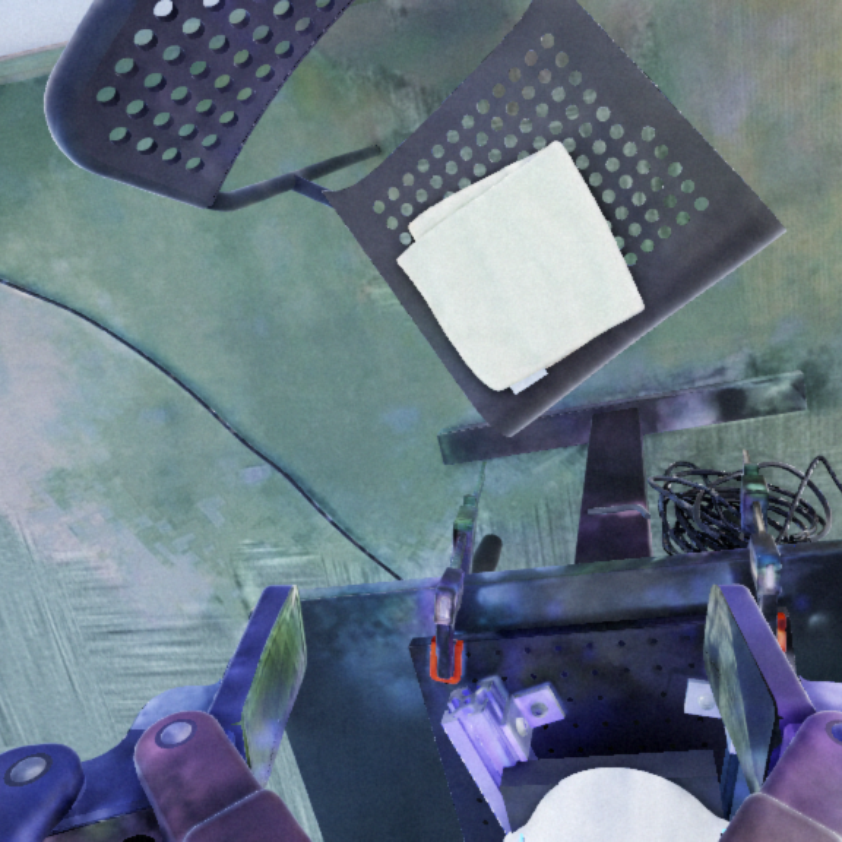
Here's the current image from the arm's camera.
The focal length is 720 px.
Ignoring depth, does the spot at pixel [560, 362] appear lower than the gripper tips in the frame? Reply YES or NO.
NO

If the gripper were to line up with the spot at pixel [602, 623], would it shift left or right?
Right

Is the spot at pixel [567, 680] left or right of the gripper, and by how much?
5.9 centimeters right

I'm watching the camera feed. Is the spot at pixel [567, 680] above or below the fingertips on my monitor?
Below

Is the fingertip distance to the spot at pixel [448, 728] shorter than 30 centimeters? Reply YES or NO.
NO

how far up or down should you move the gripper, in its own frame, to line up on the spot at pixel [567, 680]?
30.8 centimeters down

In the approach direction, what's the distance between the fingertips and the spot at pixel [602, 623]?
33.0 centimeters

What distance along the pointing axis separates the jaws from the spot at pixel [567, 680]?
32.2 centimeters

